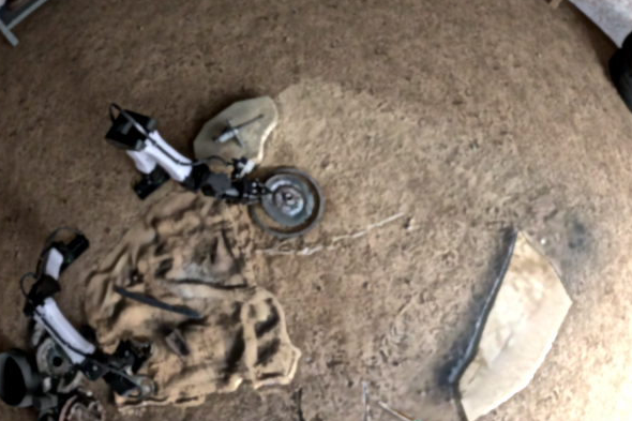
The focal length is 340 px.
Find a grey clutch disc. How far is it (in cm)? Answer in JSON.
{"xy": [275, 208], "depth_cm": 109.6}
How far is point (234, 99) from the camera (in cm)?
129.3
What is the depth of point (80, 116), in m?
1.339
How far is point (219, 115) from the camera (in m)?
1.222
